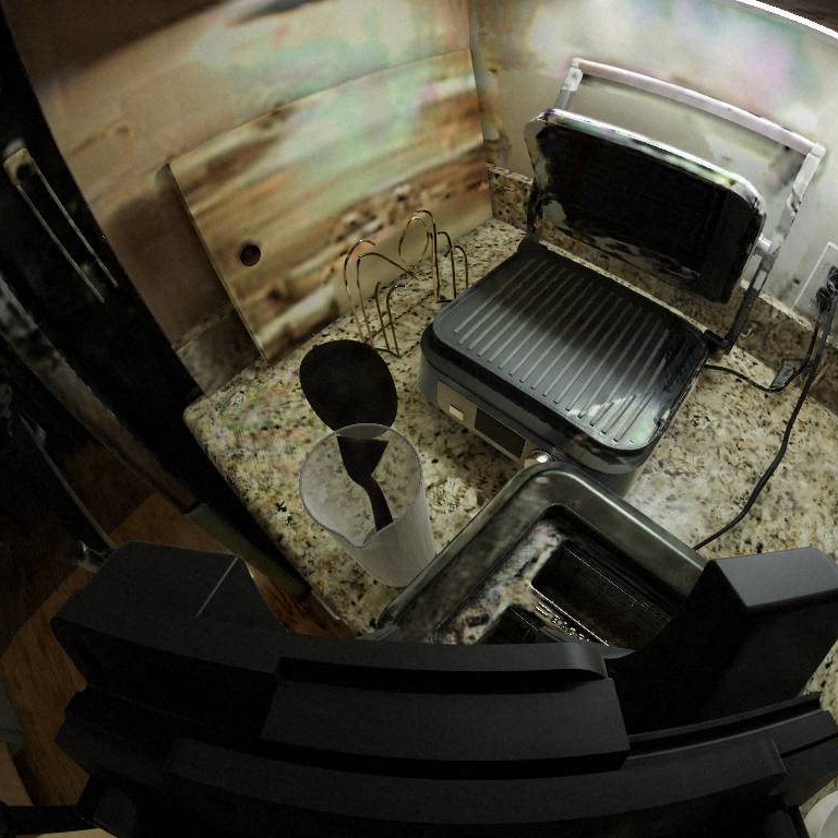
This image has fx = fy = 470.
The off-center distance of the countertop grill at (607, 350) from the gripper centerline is 15.5 centimeters right.
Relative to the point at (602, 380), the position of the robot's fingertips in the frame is lower.
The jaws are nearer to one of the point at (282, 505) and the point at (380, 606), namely the point at (380, 606).
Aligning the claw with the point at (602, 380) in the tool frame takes 14.2 centimeters right and 2.4 centimeters down.
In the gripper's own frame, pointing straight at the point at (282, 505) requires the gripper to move down.
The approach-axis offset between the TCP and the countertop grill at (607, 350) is 38.7 centimeters.
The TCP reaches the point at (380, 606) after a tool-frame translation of 8.7 centimeters left, 22.1 centimeters down and 22.1 centimeters forward.
